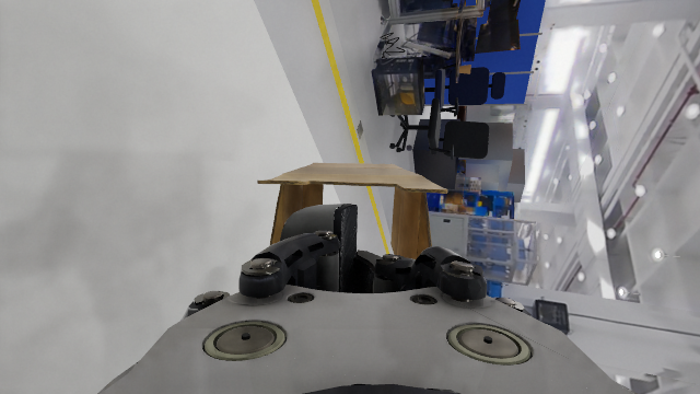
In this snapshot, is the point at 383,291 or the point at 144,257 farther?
the point at 144,257

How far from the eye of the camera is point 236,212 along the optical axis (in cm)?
42.6

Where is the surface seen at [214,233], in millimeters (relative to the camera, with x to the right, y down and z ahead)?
(-154, 42, 392)

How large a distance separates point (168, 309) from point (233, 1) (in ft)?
1.13

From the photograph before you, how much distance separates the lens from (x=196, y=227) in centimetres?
36.5

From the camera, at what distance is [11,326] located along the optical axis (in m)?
0.22

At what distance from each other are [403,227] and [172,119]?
0.24 meters

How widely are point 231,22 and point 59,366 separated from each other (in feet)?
1.19

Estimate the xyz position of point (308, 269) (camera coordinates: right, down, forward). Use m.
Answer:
(-0.011, 0.019, 0.089)

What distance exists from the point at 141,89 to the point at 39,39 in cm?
7.5

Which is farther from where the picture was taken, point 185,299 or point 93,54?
point 185,299

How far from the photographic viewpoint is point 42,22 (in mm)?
226

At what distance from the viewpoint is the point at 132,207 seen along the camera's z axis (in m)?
0.29

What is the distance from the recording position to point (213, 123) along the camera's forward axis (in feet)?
1.24

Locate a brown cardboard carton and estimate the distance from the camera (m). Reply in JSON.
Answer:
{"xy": [409, 241], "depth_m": 0.228}

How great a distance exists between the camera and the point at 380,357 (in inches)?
1.99

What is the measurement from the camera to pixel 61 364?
0.820 feet

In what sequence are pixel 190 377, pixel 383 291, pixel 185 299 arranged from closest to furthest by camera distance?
pixel 190 377 → pixel 383 291 → pixel 185 299
